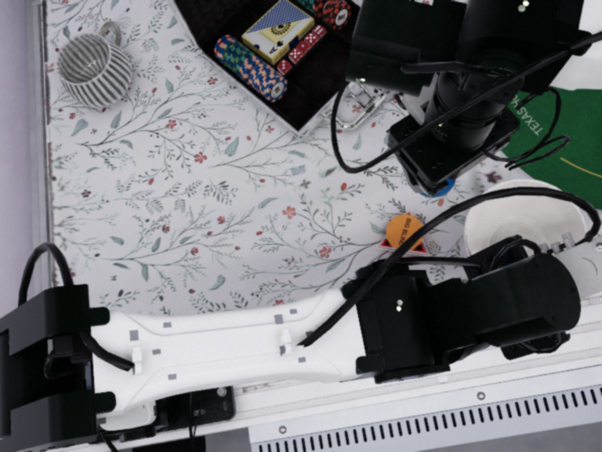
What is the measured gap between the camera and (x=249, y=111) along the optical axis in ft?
2.982

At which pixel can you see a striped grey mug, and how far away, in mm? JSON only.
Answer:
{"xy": [99, 64], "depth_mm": 969}

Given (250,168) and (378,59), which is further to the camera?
(250,168)

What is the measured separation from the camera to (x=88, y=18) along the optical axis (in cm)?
101.0

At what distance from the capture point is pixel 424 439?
748mm

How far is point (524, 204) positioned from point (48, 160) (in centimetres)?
68.9

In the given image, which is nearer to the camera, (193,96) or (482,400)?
(482,400)

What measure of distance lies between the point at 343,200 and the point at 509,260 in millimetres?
324

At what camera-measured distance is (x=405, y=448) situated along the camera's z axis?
74.8cm

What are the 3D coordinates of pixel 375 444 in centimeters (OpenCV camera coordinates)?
(9.2, 26.7, 75.6)

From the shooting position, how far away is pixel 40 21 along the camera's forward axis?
106.1 centimetres

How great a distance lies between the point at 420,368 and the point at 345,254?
37.8 centimetres

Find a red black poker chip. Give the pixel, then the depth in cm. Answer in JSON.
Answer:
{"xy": [341, 14], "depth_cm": 89.5}

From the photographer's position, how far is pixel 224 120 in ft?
2.991

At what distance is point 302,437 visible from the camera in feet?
2.536

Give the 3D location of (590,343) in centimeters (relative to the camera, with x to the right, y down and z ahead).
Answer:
(34.8, 14.1, 74.2)

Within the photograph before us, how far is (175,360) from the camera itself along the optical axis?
387mm

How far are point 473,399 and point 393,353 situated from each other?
1.201ft
